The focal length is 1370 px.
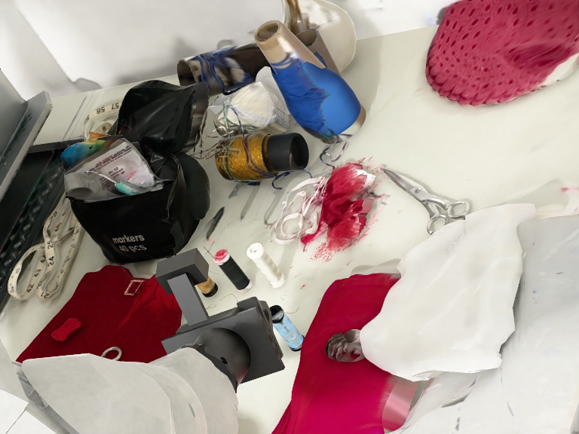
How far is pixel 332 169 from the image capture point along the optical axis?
5.319 ft

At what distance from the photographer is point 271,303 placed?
1.512m

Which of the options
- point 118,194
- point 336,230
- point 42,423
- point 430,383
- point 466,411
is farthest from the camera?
point 118,194

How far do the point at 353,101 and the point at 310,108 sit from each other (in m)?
0.057

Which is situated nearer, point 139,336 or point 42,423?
point 42,423

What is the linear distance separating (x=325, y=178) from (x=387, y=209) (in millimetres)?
119

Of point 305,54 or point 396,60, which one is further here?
point 396,60

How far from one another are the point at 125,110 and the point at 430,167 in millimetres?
421

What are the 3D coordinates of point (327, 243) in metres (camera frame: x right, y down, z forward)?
(0.043, 0.030, 1.532)

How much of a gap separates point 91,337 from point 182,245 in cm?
15.6

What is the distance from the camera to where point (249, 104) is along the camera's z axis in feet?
5.522

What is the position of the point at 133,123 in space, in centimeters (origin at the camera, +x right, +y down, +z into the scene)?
(-19.7, -11.7, 172.3)

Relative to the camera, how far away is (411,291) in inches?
52.97

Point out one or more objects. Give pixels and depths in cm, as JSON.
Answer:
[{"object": "black pouch", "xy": [142, 114], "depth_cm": 171.6}, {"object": "tall blue yarn cone", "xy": [307, 84], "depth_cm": 159.2}, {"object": "white cloth", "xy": [464, 293], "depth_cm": 130.3}, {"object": "clear plastic packet", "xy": [116, 154], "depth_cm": 165.6}, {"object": "cream measuring tape", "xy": [48, 247], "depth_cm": 177.4}, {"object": "gold thread spool", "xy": [264, 147], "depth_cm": 163.8}]

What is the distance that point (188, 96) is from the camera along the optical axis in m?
1.680

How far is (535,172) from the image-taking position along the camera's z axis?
144.8cm

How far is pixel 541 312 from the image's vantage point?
124.5 centimetres

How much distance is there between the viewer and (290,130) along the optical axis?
1714 millimetres
